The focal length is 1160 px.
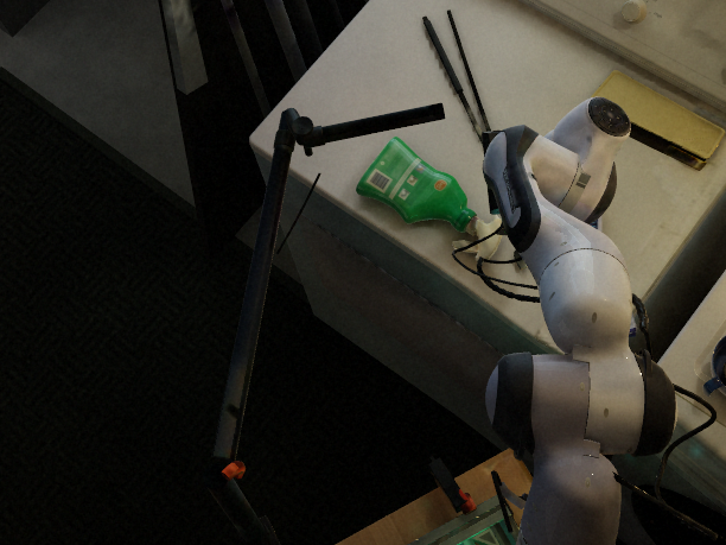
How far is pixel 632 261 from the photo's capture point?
1.944 metres

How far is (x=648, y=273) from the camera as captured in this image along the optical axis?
1.933 meters

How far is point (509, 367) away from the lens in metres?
1.315

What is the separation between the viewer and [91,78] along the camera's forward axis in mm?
3361

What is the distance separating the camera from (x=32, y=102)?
10.990 ft

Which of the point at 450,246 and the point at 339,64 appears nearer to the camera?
the point at 450,246

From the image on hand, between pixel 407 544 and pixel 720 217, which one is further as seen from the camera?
pixel 720 217

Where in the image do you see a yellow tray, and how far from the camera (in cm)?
[667,118], 203.4 cm

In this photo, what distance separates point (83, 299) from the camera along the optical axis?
121.53 inches

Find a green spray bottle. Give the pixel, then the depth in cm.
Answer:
(440,201), 198.2 cm

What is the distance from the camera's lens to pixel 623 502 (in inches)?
89.99

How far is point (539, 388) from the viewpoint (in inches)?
51.09

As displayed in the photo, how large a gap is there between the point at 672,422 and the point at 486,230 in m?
0.719

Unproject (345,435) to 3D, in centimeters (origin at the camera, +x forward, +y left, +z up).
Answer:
(285.4, 4.2, -39.8)

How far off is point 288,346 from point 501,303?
1110mm

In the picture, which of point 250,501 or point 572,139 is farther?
point 250,501

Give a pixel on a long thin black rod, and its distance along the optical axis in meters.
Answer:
[446, 62], 2.127 meters

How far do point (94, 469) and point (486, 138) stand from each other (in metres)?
1.597

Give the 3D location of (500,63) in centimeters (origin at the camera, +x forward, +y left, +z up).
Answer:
(213.0, -25.3, 38.5)

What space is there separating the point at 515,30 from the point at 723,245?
696mm
